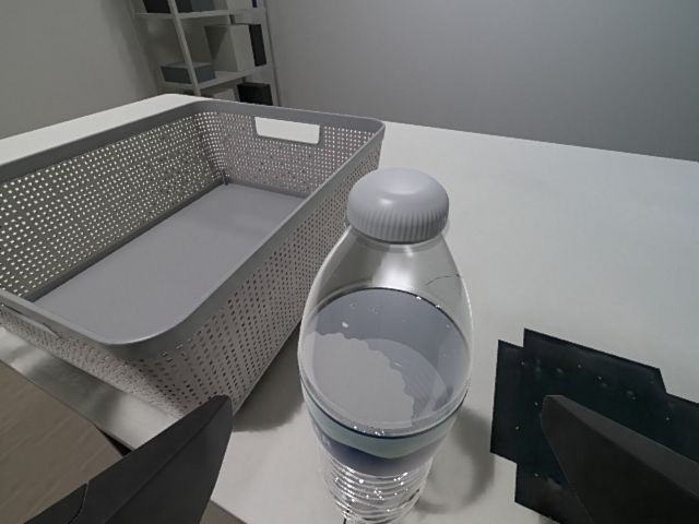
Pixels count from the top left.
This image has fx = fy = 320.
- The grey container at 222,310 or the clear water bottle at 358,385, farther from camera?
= grey container
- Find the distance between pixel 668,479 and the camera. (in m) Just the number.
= 0.057
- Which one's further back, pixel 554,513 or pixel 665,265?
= pixel 665,265
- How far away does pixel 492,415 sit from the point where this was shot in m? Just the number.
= 0.239
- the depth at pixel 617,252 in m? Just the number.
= 0.385
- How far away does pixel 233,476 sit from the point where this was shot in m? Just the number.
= 0.211
